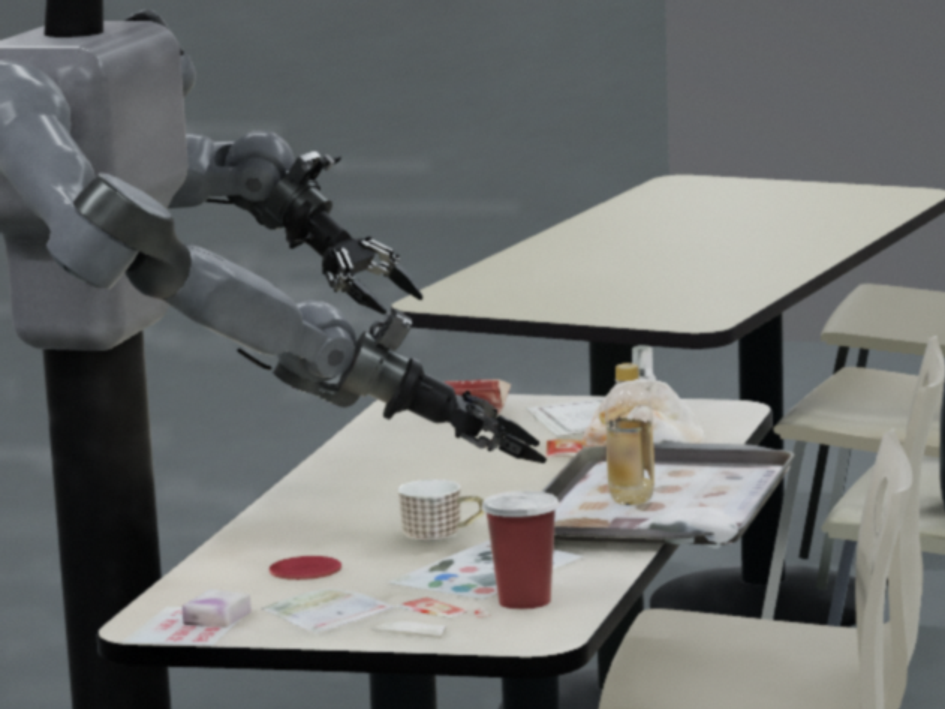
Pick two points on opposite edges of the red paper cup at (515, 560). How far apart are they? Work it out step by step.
True span ≈ 7.0 cm
Opposite edges: (492, 561), (552, 559)
Span in the image = sqrt((552 - 492)^2 + (561 - 559)^2) = 60 px
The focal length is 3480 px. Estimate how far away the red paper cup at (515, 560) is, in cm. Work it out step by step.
Depth = focal length * true span / span in the image = 3480 * 7.0 / 60 = 406.0 cm
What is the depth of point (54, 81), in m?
4.20
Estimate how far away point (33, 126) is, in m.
4.05
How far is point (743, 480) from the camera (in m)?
4.57
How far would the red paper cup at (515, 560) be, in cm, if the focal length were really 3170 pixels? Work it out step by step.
Depth = focal length * true span / span in the image = 3170 * 7.0 / 60 = 369.8 cm
